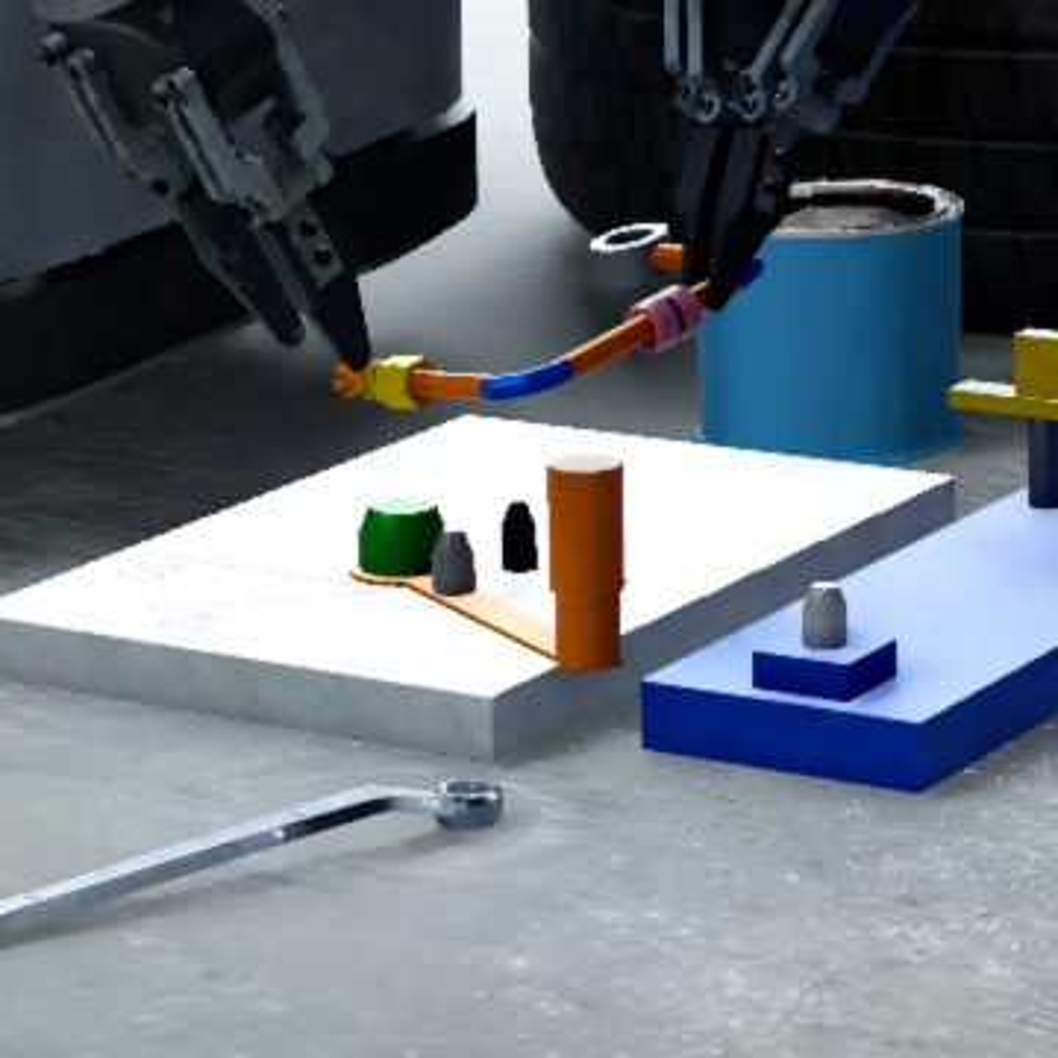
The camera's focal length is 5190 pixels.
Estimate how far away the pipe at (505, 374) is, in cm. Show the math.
True size ≈ 7.7 cm
Edge pixels: (420, 396), (648, 339)
Size in pixels = sqrt((648 - 420)^2 + (396 - 339)^2) = 235 px
Depth = focal length * true size / size in pixels = 5190 * 7.7 / 235 = 170.1 cm
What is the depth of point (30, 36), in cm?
177.7
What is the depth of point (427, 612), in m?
1.651
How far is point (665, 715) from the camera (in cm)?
156.3
